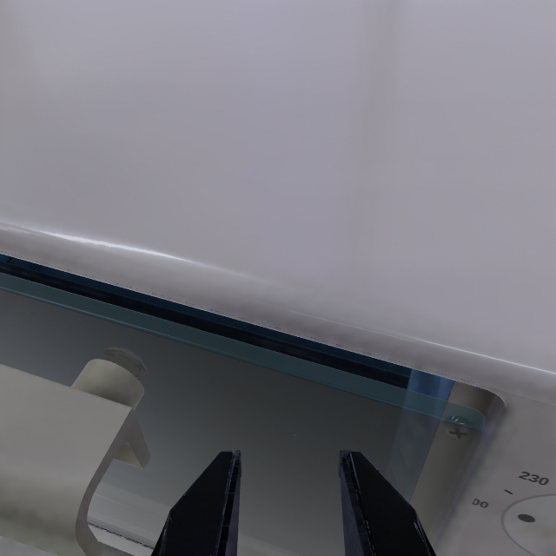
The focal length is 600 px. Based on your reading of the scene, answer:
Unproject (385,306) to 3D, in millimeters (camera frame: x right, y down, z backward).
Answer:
(17, 4, -95)

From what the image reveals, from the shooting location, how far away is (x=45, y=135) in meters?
0.128

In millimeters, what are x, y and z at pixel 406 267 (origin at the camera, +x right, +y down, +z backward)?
(21, -2, -100)

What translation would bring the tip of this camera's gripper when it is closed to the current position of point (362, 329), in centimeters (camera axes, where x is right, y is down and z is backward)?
(1.1, -2.4, 1.3)

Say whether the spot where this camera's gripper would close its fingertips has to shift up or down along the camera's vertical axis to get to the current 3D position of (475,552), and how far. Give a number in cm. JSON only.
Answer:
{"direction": "down", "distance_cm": 2.9}

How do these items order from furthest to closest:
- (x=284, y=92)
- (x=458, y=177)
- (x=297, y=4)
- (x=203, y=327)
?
(x=203, y=327)
(x=297, y=4)
(x=284, y=92)
(x=458, y=177)

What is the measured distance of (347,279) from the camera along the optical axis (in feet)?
0.323

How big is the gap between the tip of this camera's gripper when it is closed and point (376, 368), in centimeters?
14.8

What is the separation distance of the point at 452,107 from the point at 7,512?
0.388 ft

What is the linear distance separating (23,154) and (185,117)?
0.113ft

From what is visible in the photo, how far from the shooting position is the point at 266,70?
0.145 meters

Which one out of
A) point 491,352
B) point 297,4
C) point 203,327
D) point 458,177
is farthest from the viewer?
point 203,327

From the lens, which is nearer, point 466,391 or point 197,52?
point 466,391

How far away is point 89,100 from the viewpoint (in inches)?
5.39

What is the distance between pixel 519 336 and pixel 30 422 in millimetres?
81

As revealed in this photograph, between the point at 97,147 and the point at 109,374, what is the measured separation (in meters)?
0.047

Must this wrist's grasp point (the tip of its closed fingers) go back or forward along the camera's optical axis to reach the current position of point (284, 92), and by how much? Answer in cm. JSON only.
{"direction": "forward", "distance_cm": 3.1}

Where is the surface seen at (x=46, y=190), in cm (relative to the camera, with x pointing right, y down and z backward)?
(-4.5, -1.7, -11.5)

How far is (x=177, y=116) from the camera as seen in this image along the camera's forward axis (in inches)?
5.19

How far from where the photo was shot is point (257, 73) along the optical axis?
0.474 feet

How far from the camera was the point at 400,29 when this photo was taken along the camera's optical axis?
0.159 m

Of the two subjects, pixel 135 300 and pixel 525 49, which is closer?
pixel 525 49

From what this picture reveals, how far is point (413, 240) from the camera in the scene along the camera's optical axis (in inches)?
4.12

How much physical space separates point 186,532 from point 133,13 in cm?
14.2

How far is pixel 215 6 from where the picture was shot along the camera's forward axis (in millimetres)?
171

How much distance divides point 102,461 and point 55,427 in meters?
0.011

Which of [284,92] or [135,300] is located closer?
[284,92]
